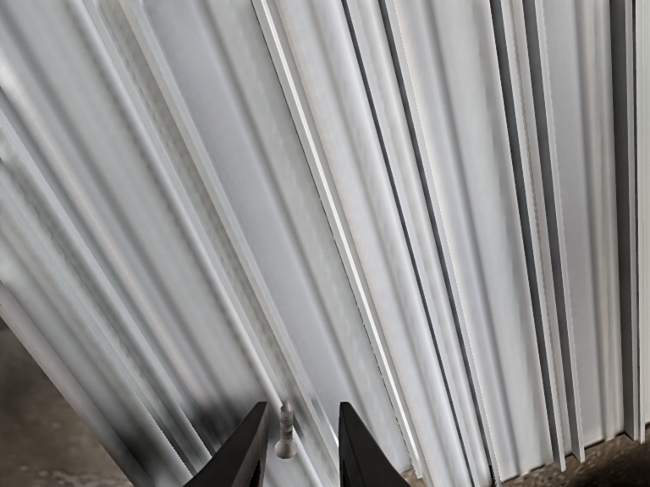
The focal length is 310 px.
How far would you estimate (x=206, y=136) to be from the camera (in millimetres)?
79

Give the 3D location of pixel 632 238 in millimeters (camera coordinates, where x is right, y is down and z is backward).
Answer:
(100, -2, -102)

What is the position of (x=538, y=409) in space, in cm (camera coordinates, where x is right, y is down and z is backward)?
(8.5, 6.6, -12.3)

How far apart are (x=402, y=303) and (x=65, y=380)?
10.2cm

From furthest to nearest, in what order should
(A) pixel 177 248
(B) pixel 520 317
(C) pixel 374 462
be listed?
(B) pixel 520 317 → (A) pixel 177 248 → (C) pixel 374 462

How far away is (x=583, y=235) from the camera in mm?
103

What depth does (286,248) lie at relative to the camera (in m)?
0.09

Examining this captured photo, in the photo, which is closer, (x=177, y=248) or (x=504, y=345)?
(x=177, y=248)

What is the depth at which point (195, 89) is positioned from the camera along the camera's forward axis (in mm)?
76

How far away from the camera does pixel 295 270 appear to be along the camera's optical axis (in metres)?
0.09

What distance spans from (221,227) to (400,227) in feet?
0.17

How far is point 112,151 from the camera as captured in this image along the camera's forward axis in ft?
0.25

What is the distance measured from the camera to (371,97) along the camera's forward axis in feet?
0.26

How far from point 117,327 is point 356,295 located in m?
0.07

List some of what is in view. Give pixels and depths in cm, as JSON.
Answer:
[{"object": "screw", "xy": [281, 447], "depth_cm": 10.1}]

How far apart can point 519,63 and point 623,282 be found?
0.09 metres

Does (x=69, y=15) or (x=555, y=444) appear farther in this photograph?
(x=555, y=444)

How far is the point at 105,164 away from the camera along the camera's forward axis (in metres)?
0.08
